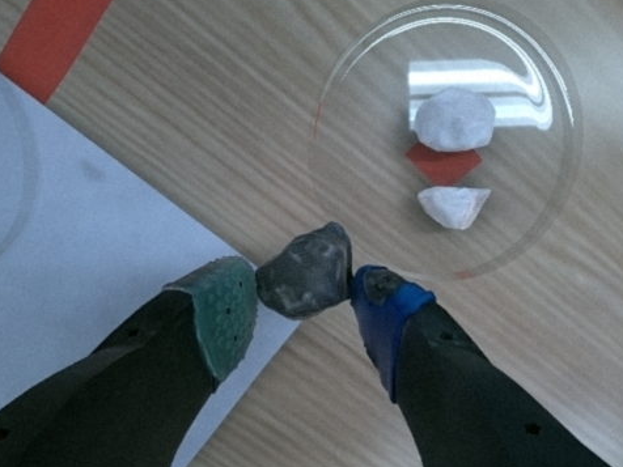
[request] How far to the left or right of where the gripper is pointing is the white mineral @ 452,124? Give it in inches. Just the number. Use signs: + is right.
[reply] 1.9
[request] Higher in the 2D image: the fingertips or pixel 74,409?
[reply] the fingertips
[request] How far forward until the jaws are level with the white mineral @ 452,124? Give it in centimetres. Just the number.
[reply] 4.1
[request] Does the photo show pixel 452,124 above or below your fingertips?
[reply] above
